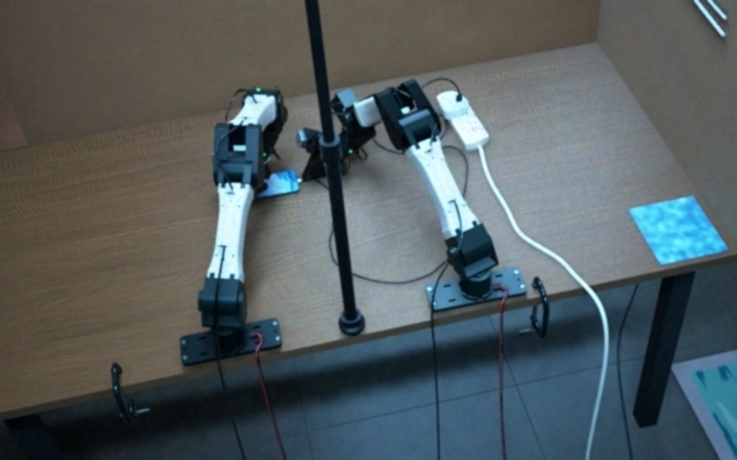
[request] which one closer to camera, the point at <203, 443> or the white power strip at pixel <471, 138>?
[reply] The white power strip at pixel <471, 138>
[request] depth of the white charger plug adapter at pixel <456, 110>
[cm]
[reply] 230 centimetres
[request] Straight-line distance, the point at <637, 105> to the white power strip at pixel <471, 138>? [cm]
[reply] 44 centimetres
[request] Does the camera see the point at <630, 373> from a shorter distance than the point at <595, 167>?
[reply] No
[request] Depth of the blue leaflet at pixel <674, 225> from the viewer? [cm]
[reply] 205 centimetres
[request] i need the depth for the point at <529, 103>
[cm]
[reply] 238 centimetres
[request] Tell me how far into the scene the point at <670, 387> sits, measured from the camera. [cm]
[reply] 263 centimetres
[request] is the point at <544, 70> closer than 500 centimetres to the camera
[reply] Yes
